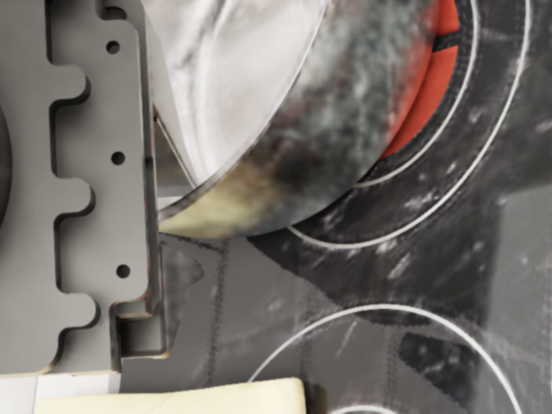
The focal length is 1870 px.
Q1. Estimate the true distance between pixel (x=266, y=134) and pixel (x=263, y=205).
a. 0.217 m
b. 0.106 m
c. 0.052 m
d. 0.025 m
A1. d. 0.025 m

Q2. Compute the depth of pixel (x=266, y=134) in camera coordinates.
a. 0.401 m
b. 0.249 m
A2. a. 0.401 m

Q3. Camera distance of pixel (x=276, y=403)?
a. 0.687 m
b. 0.430 m
A3. b. 0.430 m

